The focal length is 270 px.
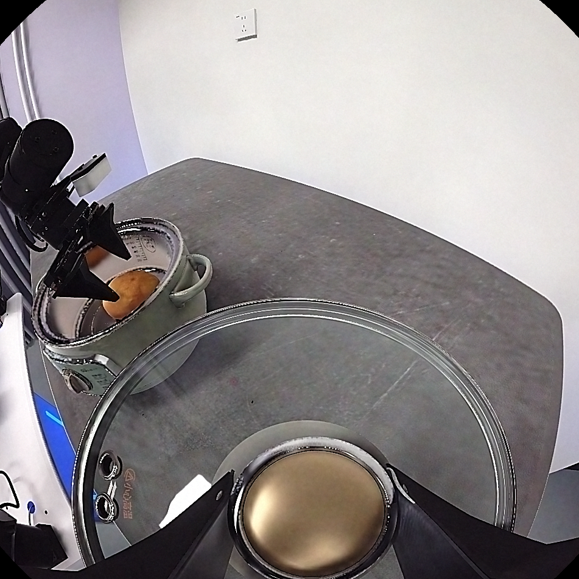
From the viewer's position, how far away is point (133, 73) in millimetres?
927

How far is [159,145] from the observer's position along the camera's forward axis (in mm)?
1166

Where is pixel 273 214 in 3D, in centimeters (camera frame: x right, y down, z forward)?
(-3.9, -17.7, 60.6)

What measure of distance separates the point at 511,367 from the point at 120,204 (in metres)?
1.085

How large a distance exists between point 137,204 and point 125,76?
1116 mm

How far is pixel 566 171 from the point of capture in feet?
0.842

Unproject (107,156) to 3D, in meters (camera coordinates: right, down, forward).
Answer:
(-1.086, -0.801, 1.186)

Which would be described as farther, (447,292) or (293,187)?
(293,187)

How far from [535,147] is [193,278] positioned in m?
0.617

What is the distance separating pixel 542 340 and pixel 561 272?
0.173 metres

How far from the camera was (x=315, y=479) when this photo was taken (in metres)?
0.054

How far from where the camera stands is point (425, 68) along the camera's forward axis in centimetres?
33.9

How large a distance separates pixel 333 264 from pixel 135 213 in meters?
0.591

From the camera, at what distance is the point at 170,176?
33.80 inches

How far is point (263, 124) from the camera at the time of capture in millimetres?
690

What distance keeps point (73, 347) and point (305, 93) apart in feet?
2.291

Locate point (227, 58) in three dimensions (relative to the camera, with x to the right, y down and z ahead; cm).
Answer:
(-19.6, -72.4, 59.3)

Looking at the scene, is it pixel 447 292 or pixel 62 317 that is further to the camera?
pixel 447 292

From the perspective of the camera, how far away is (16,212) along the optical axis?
0.170 metres

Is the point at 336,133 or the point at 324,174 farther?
the point at 324,174

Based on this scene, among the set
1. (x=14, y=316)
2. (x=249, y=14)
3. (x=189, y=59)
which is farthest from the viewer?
(x=189, y=59)

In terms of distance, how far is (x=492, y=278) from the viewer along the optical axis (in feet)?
1.453

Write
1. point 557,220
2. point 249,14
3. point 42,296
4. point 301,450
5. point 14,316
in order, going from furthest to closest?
point 249,14 → point 14,316 → point 557,220 → point 42,296 → point 301,450
